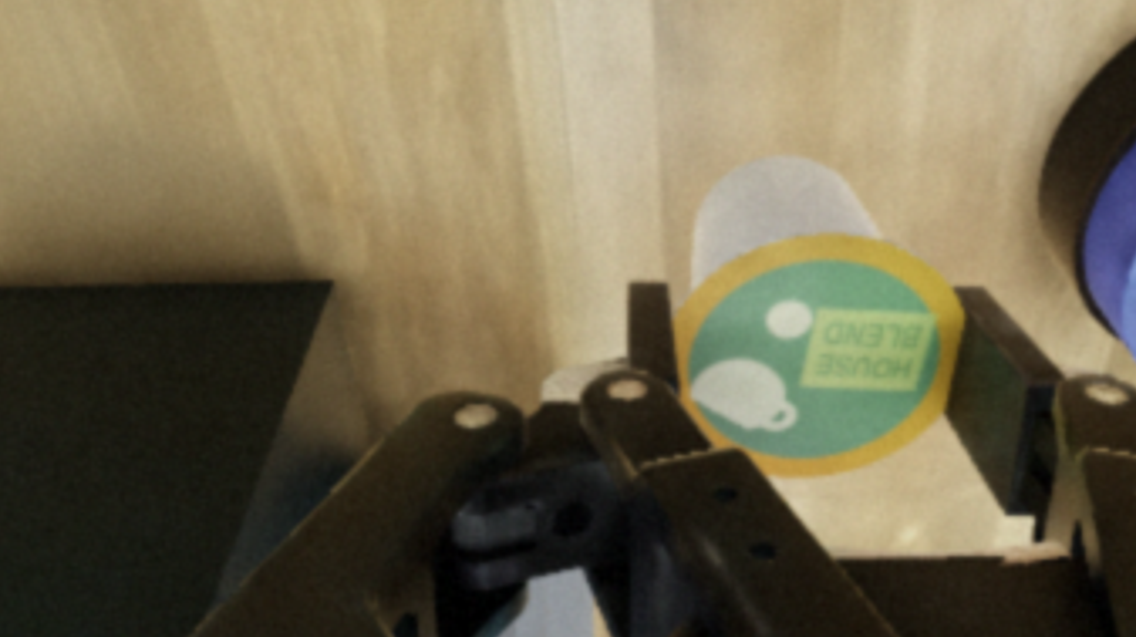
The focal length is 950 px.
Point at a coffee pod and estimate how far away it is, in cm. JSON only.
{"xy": [861, 338], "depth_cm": 15.4}
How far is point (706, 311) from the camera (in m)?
0.151
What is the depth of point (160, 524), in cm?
22.2
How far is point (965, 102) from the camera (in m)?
0.285
